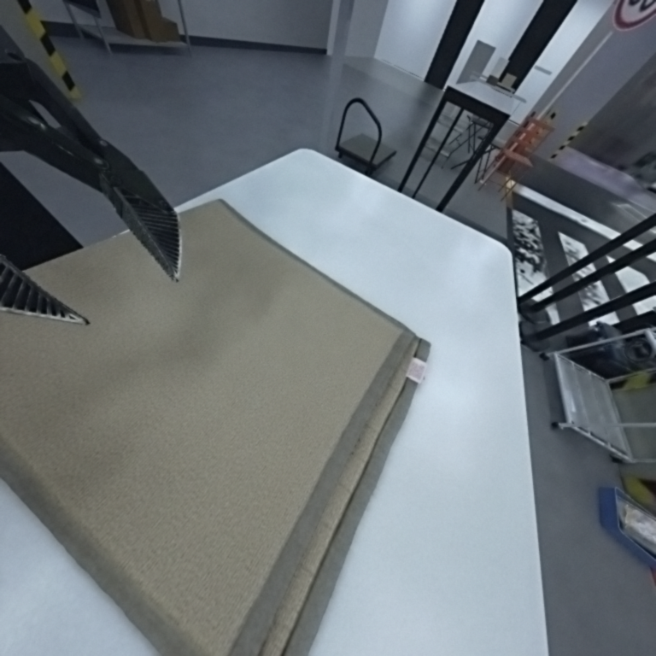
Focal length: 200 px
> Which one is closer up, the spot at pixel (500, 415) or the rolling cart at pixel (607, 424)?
spot at pixel (500, 415)
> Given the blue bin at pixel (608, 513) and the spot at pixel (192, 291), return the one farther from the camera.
blue bin at pixel (608, 513)
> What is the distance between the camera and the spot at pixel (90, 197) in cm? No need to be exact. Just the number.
130
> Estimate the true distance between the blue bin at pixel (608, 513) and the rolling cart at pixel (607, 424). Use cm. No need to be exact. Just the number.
43
